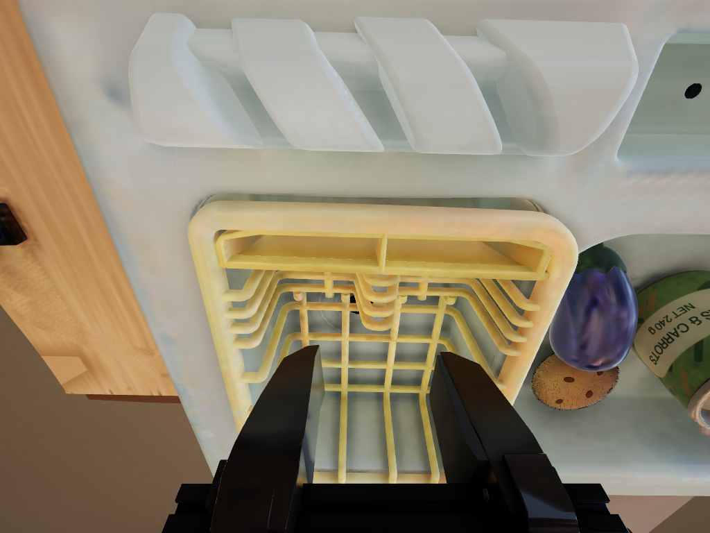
Depth of point <187, 506> from the viewer? Answer: 7.6 cm.
From the camera's viewpoint, is point <290, 393> closer in than the yellow dish rack at <438, 255>? Return a boolean. Answer: True
Please identify which of point <182, 93> and point <170, 205> is nearest the camera. Answer: Point <182, 93>.
